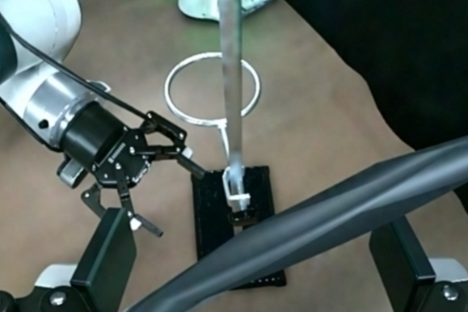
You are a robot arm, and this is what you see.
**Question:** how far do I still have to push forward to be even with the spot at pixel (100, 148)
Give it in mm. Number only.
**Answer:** 239

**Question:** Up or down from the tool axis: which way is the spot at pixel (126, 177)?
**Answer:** down

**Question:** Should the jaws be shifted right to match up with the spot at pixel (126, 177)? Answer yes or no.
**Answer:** No.

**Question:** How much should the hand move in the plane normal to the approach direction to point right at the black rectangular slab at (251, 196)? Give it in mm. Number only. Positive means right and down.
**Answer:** 9, 229

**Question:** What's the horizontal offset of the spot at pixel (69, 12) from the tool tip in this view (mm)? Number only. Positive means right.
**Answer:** -199

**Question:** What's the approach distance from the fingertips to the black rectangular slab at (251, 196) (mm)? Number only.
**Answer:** 381

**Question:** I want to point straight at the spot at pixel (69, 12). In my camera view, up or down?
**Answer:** up

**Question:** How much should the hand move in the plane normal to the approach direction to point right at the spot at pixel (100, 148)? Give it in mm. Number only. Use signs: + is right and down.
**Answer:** -166, 80

